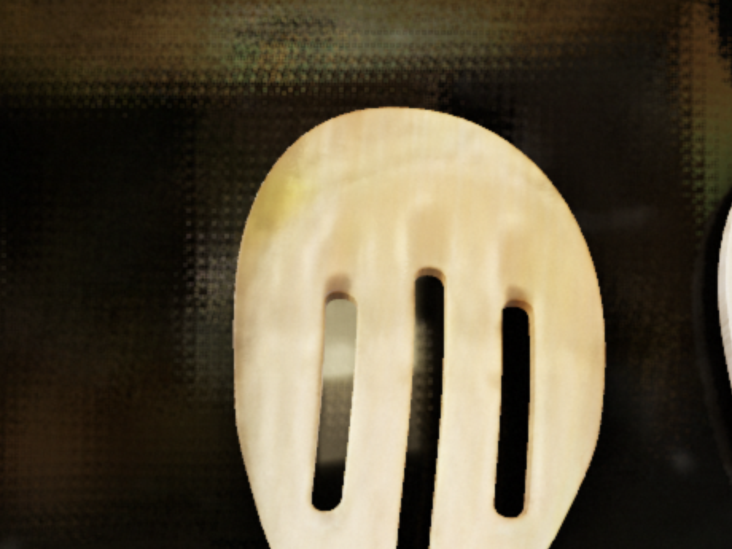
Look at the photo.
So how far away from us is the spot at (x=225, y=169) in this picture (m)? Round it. Around 0.19 metres
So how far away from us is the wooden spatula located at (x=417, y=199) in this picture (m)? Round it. Around 0.17 metres
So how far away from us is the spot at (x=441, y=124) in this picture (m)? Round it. Around 0.17 metres
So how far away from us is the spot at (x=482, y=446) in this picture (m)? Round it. Around 0.16 metres
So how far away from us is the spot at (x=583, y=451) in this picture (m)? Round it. Around 0.16 metres
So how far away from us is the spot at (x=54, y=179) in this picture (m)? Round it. Around 0.19 metres
